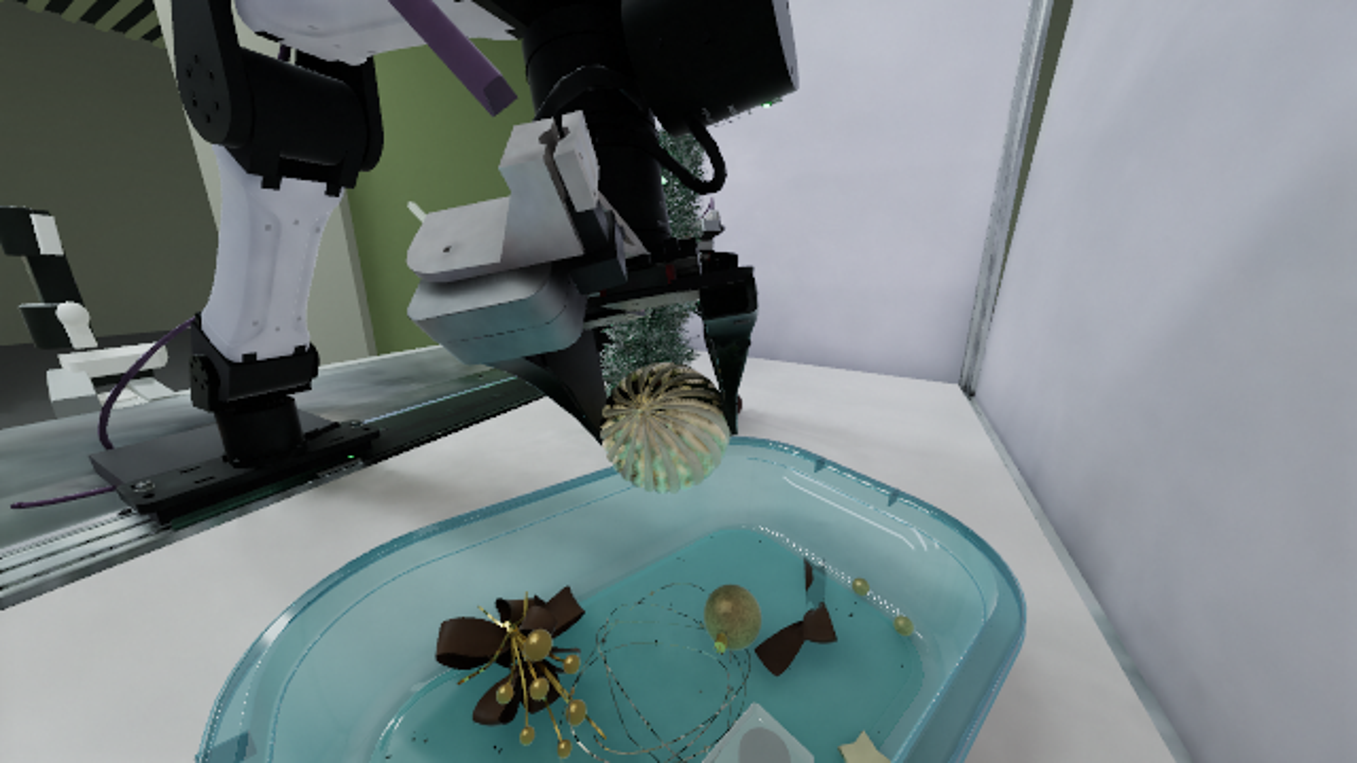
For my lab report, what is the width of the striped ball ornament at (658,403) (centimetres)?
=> 7.2
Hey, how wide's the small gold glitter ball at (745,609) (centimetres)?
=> 3.7
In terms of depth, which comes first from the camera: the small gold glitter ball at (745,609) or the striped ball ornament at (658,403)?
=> striped ball ornament
